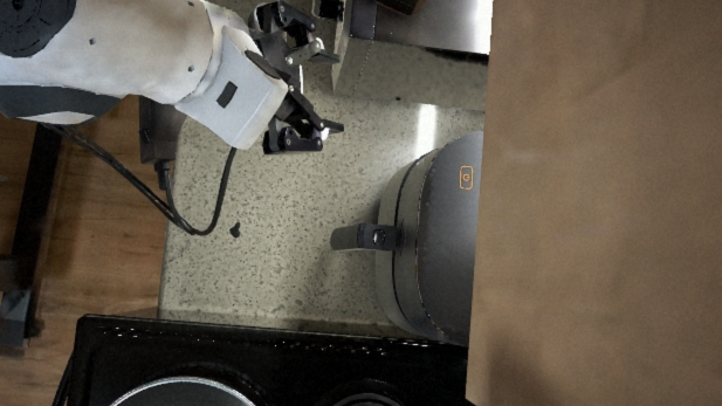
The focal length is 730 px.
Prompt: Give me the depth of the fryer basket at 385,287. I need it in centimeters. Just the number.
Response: 100.3

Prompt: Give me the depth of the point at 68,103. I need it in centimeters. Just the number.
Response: 52.9

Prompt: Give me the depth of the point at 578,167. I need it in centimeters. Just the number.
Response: 34.5

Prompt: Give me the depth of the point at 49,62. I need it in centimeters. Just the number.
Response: 46.8

